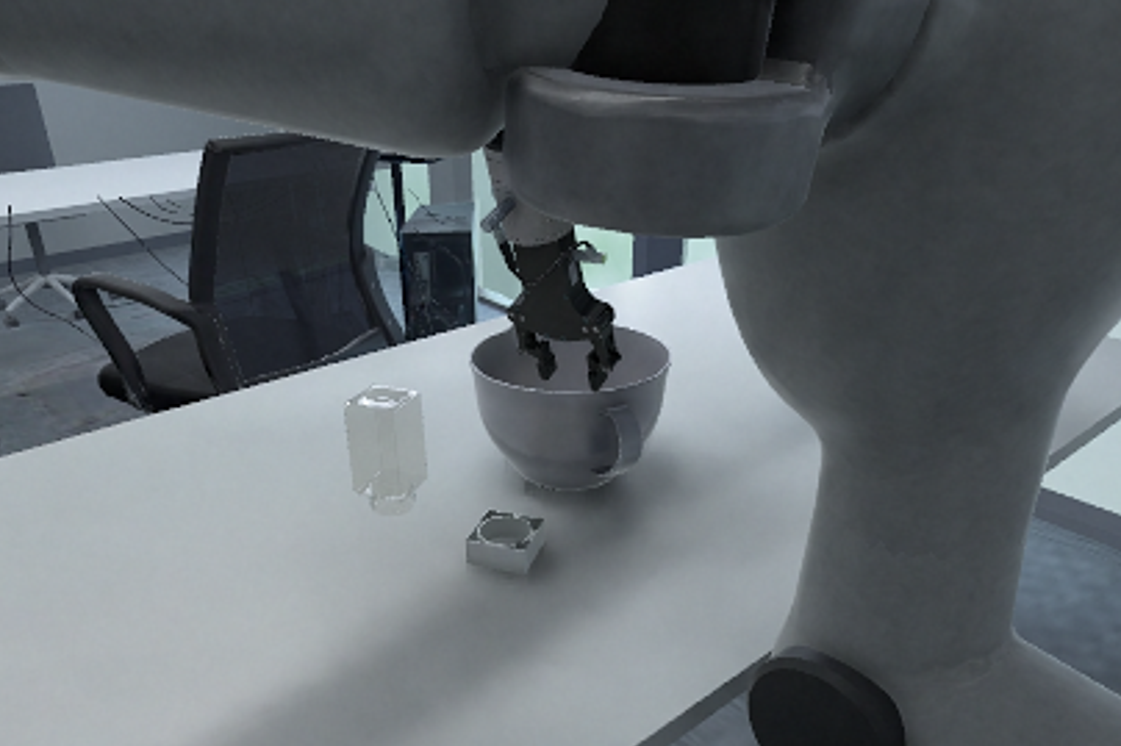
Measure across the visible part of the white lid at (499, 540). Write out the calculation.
Actual size ≈ 6.9 cm
Edge pixels: (466, 535), (540, 547)
Apparent size = √((540 − 466)² + (547 − 535)²) = 75 px
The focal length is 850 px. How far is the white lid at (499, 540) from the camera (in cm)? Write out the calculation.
Distance = focal length × actual size / apparent size = 850 × 6.9 / 75 = 78.2 cm
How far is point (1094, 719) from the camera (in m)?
0.440
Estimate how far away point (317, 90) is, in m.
0.257
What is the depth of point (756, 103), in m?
0.225
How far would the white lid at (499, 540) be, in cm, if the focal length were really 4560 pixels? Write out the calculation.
Distance = focal length × actual size / apparent size = 4560 × 6.9 / 75 = 419.5 cm
